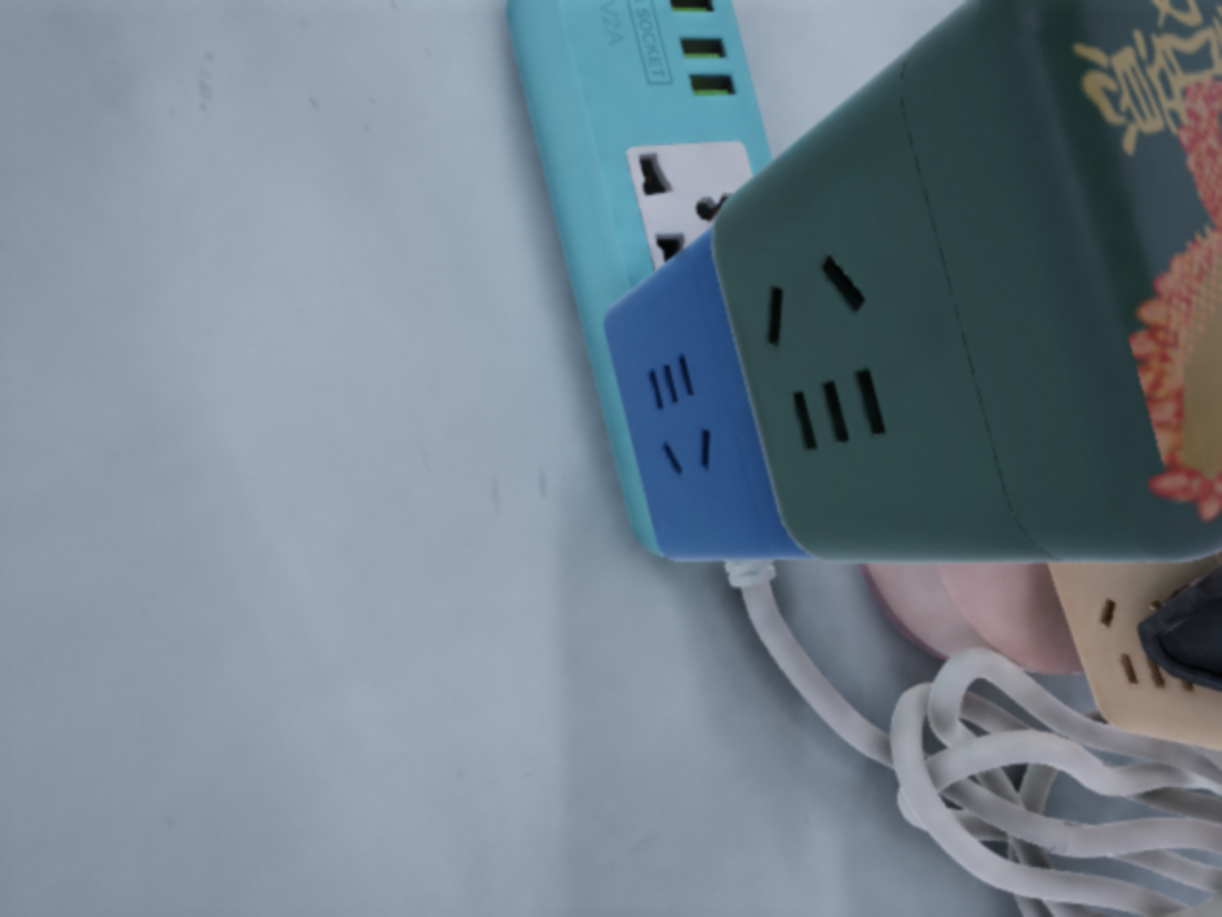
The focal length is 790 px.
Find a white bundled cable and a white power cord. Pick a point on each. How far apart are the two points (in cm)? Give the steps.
White bundled cable: pixel (970, 753), depth ≈ 19.3 cm
White power cord: pixel (799, 667), depth ≈ 20.0 cm
Gap in the image plane ≈ 4.5 cm
Depth gap = 20.0 - 19.3 = 0.7 cm
Total distance = sqrt(gap in the image plane^2 + depth gap^2) = sqrt(4.5^2 + 0.7^2) = 4.6 cm
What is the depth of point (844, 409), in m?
0.096
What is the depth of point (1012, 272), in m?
0.072
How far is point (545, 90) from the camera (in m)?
0.199
